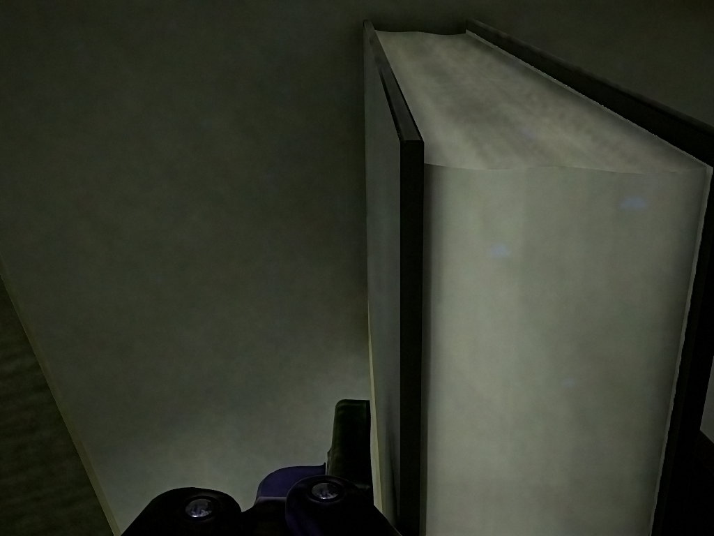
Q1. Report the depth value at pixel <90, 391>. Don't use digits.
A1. Thirty-seven centimetres.

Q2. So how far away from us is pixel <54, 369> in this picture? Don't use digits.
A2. Thirty-seven centimetres.

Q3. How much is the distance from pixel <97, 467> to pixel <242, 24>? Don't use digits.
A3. Twenty-four centimetres.

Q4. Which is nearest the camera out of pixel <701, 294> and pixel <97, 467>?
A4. Pixel <701, 294>.

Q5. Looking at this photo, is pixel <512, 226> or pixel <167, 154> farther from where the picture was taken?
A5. Pixel <167, 154>.

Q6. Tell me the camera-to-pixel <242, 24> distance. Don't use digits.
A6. Thirty-two centimetres.

